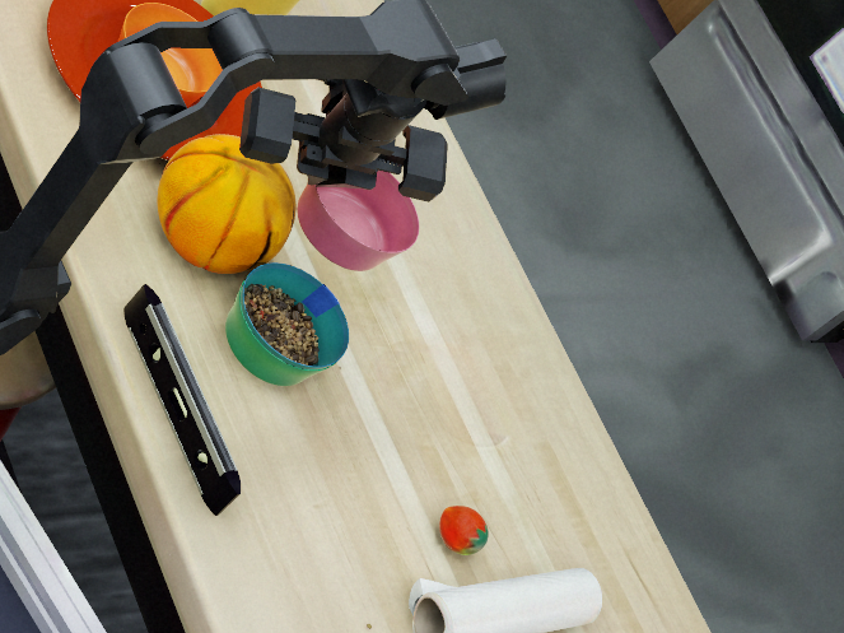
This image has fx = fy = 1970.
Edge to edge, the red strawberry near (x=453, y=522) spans 5 centimetres.
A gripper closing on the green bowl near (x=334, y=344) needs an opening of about 12 centimetres.
